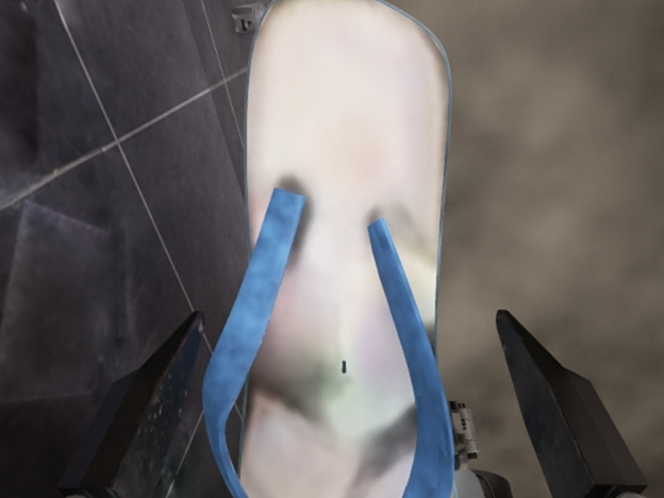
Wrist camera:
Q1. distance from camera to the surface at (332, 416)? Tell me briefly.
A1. The surface at (332, 416) is at a depth of 16.3 cm.

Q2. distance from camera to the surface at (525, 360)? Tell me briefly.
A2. The surface at (525, 360) is at a depth of 11.5 cm.

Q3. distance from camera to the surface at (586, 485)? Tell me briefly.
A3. The surface at (586, 485) is at a depth of 8.5 cm.

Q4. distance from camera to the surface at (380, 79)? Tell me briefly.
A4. The surface at (380, 79) is at a depth of 14.3 cm.

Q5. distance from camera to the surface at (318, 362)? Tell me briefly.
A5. The surface at (318, 362) is at a depth of 16.0 cm.

